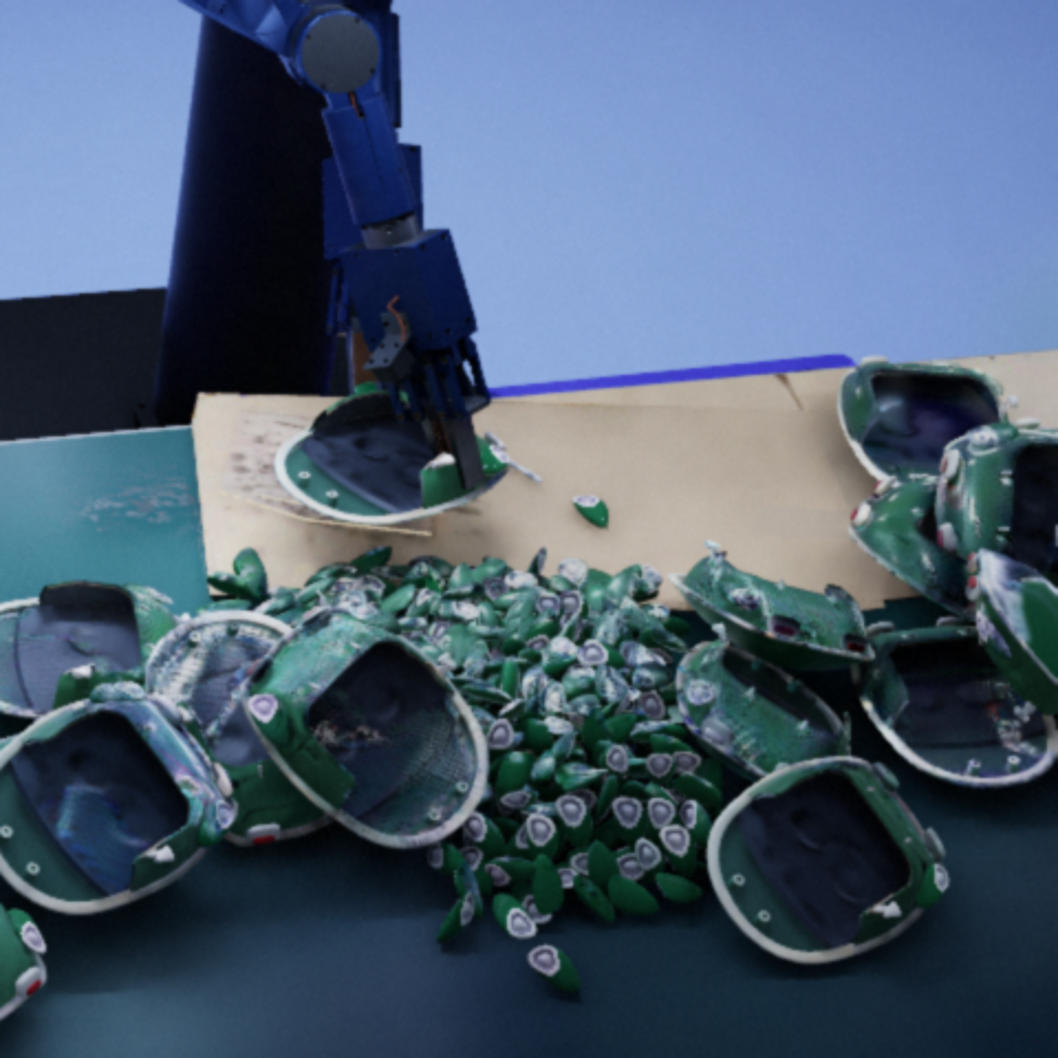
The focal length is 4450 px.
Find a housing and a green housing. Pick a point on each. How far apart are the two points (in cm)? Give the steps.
Housing: pixel (858, 843), depth ≈ 315.4 cm
Green housing: pixel (402, 486), depth ≈ 334.9 cm
Gap across the image ≈ 41.0 cm
Depth gap = 334.9 - 315.4 = 19.5 cm
Distance = √(gap across the image² + depth gap²) = √(41.0² + 19.5²) = 45.4 cm
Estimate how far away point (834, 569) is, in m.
3.47
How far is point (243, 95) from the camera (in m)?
3.81
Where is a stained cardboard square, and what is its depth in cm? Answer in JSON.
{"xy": [234, 481], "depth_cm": 345.2}
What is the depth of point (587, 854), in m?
3.13
